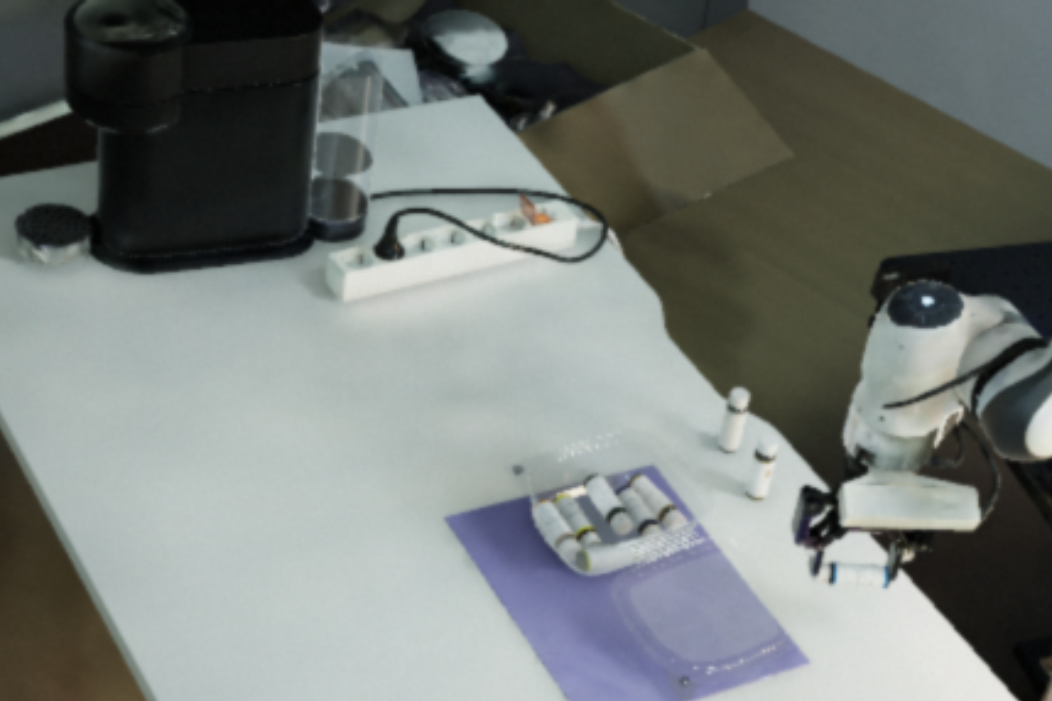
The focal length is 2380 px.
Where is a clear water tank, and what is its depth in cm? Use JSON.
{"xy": [346, 140], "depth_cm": 278.0}
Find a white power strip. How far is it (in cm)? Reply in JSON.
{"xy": [359, 280], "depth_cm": 277.1}
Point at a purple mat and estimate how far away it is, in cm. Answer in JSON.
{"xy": [638, 687], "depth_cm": 235.1}
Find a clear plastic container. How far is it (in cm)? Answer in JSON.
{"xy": [670, 584], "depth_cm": 241.4}
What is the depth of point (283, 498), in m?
2.500
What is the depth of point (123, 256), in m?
2.779
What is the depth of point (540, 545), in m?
2.495
